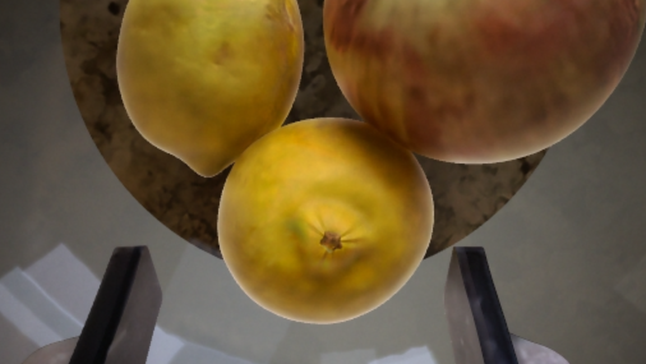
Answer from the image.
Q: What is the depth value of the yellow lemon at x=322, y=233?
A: Around 5.0 inches.
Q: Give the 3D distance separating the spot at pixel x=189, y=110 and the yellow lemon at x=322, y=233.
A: Straight line: 2.0 inches.
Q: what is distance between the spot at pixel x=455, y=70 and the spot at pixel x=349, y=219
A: roughly 1.7 inches
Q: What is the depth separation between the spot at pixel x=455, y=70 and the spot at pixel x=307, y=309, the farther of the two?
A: My estimate is 0.8 inches.
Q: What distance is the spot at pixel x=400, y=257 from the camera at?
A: About 5.4 inches from the camera.
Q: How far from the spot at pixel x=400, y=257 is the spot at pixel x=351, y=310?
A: About 0.8 inches apart.
